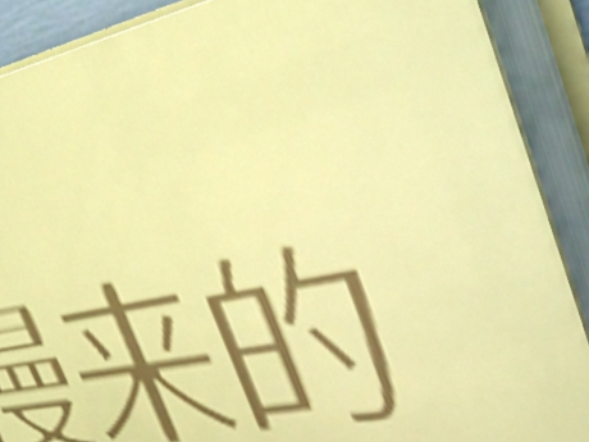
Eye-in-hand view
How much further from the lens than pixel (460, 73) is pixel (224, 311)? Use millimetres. The additional distance from the camera to pixel (224, 311), beyond pixel (460, 73), is 22 millimeters.
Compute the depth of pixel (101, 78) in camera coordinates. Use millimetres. The camera is separated from pixel (101, 78) by 112 millimeters.
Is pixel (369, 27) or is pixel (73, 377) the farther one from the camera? Of pixel (369, 27) and pixel (73, 377), the one with the larger depth is pixel (73, 377).
